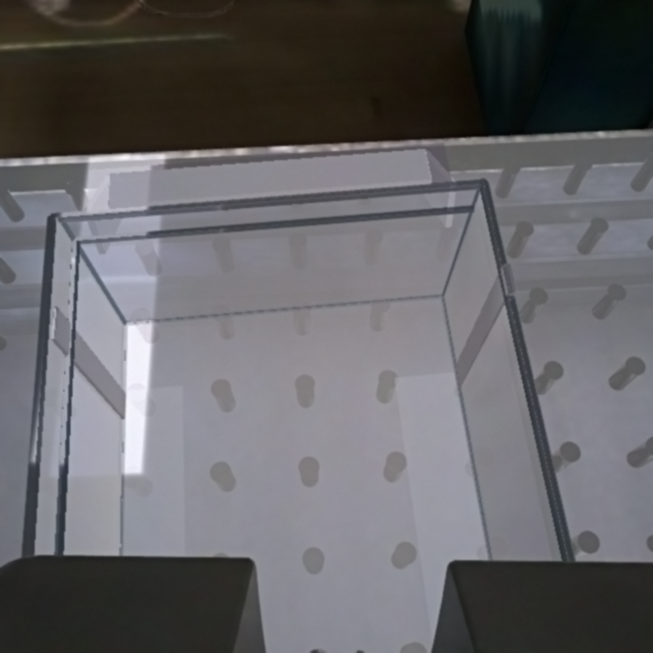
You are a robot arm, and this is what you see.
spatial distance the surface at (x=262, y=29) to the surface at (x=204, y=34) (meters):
0.11
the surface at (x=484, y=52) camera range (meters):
1.18
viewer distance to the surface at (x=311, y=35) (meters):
1.30
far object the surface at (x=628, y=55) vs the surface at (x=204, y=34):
surface at (x=204, y=34)
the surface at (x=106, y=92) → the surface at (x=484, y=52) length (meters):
0.65
